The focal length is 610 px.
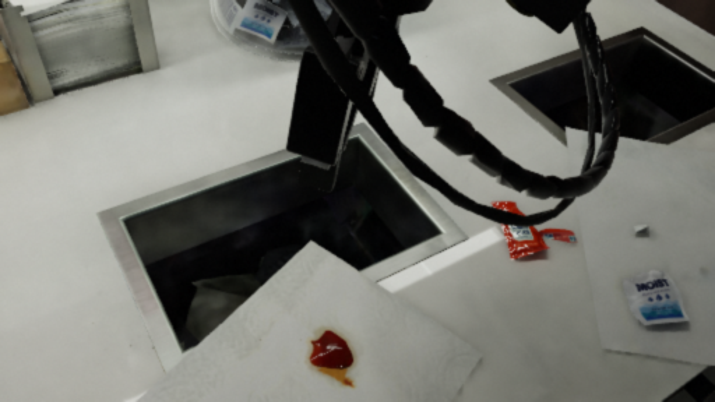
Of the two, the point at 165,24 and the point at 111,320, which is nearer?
the point at 111,320

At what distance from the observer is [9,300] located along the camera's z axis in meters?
0.489

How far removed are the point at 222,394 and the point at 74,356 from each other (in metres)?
0.118

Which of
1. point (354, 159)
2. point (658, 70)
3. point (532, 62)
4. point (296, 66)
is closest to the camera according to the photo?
point (354, 159)

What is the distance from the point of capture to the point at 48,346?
0.465m

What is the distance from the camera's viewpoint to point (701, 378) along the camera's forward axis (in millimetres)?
543

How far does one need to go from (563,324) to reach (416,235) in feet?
0.557

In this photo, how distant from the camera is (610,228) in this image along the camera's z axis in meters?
0.596

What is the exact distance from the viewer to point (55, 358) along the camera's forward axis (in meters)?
0.460

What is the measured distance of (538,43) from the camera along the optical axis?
81.8 cm

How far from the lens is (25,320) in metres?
0.479

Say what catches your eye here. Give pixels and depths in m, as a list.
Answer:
- red sachet [527,244]: 0.565 m
- grey napkin holder [16,28]: 0.591 m
- blue white wipe sachet [647,306]: 0.529 m

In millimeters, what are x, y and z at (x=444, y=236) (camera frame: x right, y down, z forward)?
(82, 33, 571)

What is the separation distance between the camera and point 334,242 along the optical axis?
3.080ft

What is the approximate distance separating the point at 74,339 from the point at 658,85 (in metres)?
0.799

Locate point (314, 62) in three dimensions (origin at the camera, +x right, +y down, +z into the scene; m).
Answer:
(-0.020, -0.064, 0.282)

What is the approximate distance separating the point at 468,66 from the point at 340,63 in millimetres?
650

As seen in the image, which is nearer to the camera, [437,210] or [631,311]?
[631,311]
